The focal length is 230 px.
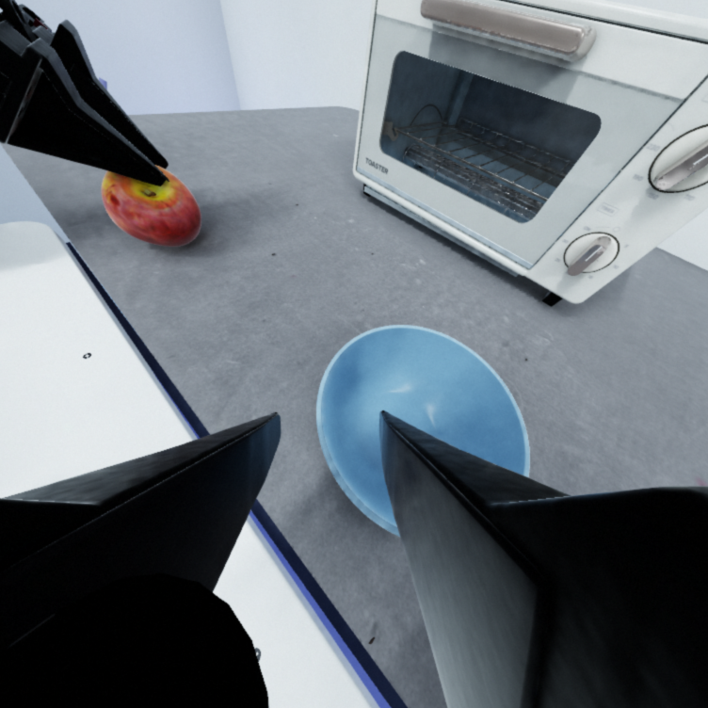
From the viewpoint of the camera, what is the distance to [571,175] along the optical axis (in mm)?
207

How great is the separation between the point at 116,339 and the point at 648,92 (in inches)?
17.29

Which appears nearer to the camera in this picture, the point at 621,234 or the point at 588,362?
the point at 621,234

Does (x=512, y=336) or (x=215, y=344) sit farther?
(x=512, y=336)

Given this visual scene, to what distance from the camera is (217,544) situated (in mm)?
53

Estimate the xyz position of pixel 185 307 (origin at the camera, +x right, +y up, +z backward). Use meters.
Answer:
(-0.155, 0.044, -0.213)

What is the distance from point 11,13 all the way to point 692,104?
0.430 m

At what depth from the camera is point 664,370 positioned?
0.850 feet

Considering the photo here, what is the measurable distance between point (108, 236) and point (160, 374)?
179 millimetres

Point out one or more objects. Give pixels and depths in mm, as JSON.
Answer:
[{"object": "apple", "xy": [142, 206], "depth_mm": 198}]

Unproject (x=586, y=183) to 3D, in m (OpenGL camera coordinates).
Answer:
(0.208, 0.155, -0.203)

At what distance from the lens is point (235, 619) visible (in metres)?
0.012

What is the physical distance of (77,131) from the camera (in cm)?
16.3

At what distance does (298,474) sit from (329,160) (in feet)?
1.779

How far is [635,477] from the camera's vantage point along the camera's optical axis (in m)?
0.187

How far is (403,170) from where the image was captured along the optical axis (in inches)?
11.98

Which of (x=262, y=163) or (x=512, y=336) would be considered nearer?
(x=512, y=336)

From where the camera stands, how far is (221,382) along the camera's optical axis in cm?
18.0
